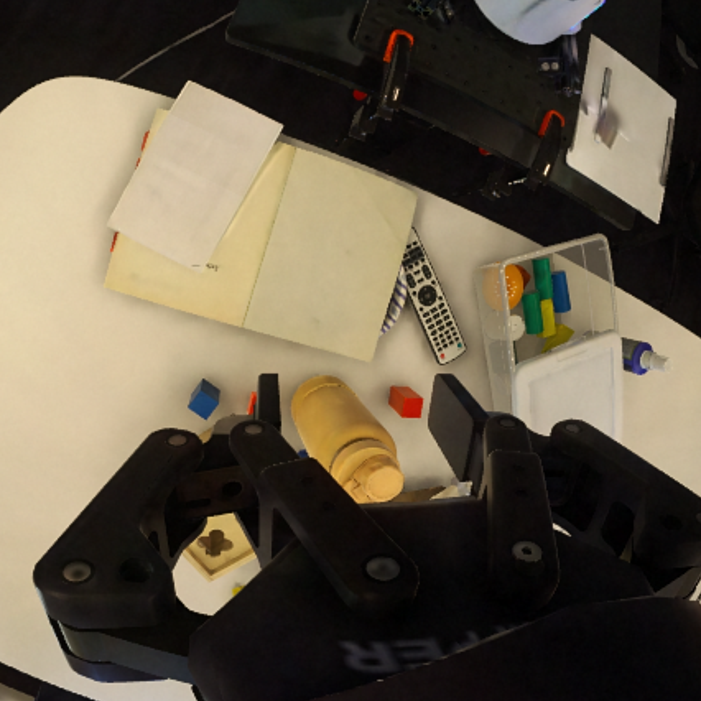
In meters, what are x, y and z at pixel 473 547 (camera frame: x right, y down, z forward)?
(0.024, 0.037, 0.086)

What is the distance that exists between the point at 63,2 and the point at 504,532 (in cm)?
169.2

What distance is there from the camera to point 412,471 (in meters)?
0.77

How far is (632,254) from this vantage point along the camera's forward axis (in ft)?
5.61

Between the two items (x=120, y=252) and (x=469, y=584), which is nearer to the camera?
(x=469, y=584)

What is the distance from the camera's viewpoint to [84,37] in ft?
3.56

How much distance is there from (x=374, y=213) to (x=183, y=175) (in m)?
0.25

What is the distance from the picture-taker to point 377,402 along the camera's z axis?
0.72 m

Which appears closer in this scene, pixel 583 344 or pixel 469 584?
pixel 469 584

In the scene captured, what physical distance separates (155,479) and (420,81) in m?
0.54

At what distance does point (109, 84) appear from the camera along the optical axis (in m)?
0.54

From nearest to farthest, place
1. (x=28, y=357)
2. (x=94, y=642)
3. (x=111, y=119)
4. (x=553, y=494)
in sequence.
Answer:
1. (x=94, y=642)
2. (x=553, y=494)
3. (x=111, y=119)
4. (x=28, y=357)

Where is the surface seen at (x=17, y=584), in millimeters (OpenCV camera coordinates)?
(-553, 429, 647)

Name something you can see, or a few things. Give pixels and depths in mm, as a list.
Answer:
- clear plastic bin (591, 287): 697 mm
- yellow water bottle (321, 399): 605 mm
- white paper (199, 198): 562 mm
- white square board (611, 129): 571 mm
- cream book (315, 229): 606 mm

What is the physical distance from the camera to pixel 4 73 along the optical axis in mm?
1040

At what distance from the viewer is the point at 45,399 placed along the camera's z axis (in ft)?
1.98

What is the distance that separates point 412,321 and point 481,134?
0.29m

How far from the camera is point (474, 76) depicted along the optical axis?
0.50m
